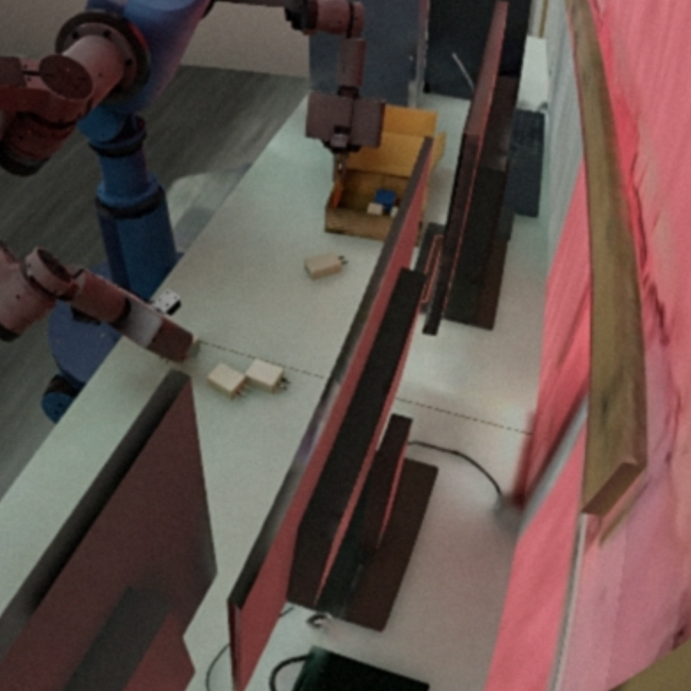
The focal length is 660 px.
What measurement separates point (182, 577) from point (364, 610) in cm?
30.6

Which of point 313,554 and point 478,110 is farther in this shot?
point 478,110

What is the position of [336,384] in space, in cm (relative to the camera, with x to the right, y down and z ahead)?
(-0.6, 2.6, 44.3)

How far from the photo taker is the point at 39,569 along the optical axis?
0.281m

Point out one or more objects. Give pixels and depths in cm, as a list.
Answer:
- black monitor [458, 278]: 109.1 cm

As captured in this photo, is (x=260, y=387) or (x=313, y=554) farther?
(x=260, y=387)

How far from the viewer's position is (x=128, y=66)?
920 millimetres

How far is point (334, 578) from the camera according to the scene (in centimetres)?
74.2

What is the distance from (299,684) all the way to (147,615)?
34.4 centimetres

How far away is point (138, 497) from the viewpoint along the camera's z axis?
13.66 inches

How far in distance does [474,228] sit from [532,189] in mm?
452

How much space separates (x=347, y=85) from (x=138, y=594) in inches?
37.44

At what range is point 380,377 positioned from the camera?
570mm

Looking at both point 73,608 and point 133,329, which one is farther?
point 133,329

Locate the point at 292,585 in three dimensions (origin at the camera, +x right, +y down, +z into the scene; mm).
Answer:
(-41, 215, 568)

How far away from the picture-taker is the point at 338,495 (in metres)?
0.493

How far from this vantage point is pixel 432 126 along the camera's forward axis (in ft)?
4.188

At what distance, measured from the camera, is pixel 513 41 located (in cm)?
138.9
